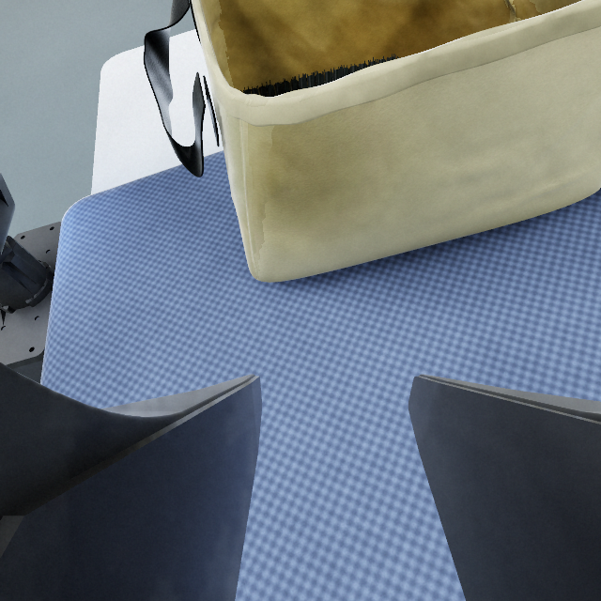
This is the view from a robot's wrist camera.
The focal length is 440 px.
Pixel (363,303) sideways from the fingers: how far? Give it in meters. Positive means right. +0.034
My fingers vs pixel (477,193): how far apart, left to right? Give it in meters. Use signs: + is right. +0.096
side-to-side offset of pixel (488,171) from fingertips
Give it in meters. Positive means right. +0.095
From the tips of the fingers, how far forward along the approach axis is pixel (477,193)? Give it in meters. 0.171
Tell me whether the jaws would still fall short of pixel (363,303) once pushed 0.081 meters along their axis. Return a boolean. True
